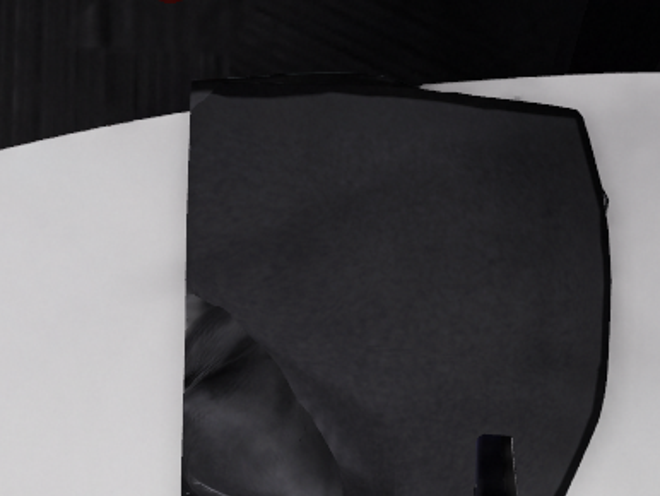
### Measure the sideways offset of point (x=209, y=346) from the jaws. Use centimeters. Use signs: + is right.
-11.8

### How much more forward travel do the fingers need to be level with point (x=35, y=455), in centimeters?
11.3

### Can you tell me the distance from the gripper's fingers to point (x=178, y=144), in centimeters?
20.8

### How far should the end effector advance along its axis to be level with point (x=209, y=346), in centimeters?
11.6

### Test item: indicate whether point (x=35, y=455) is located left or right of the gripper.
left

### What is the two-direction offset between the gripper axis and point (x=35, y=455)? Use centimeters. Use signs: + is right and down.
-18.1, 4.6

